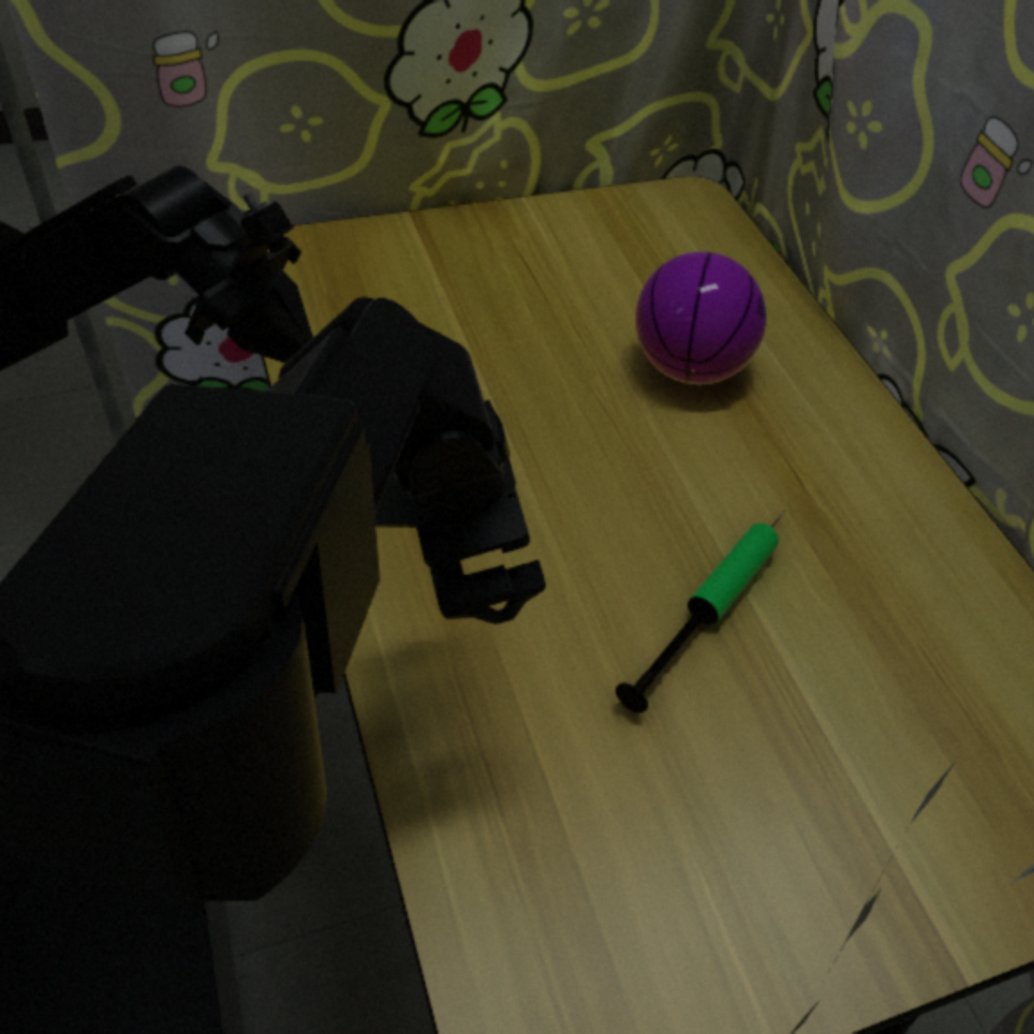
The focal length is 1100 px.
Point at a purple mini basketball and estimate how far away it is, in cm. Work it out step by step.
Position in the image: (688, 336)
Edge pixels: (701, 251), (701, 383)
Size in the image = 383 - 251 = 132 px
True size ~ 12.8 cm
Distance from the camera = focal length * true size / size in the image = 1100 * 12.8 / 132 = 106.7 cm
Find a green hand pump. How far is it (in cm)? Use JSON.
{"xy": [729, 577], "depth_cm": 92.9}
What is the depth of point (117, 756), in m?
0.312
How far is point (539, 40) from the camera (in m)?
1.228
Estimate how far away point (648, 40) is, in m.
1.290
